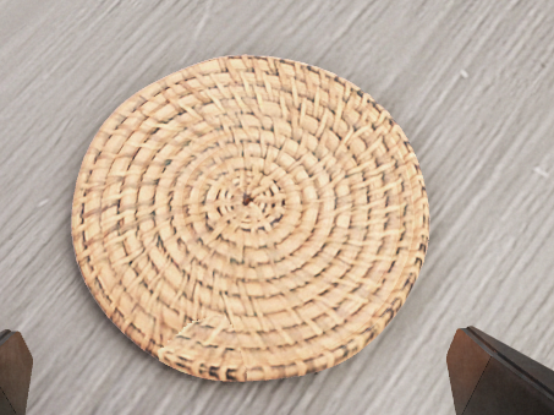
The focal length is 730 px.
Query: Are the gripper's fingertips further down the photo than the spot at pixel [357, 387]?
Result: no
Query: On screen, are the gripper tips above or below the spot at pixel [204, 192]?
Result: below
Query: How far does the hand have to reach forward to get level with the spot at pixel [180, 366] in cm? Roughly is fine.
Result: about 2 centimeters
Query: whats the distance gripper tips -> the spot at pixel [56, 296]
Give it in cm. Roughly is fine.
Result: about 9 centimeters
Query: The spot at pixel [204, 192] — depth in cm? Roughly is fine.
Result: about 22 centimeters
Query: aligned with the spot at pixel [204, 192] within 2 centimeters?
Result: no
